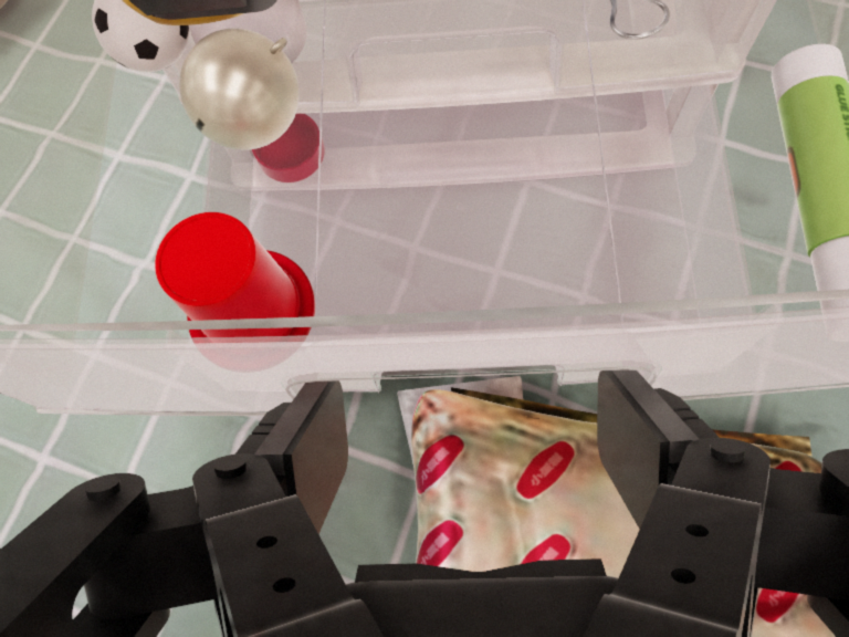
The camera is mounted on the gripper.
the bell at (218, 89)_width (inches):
1
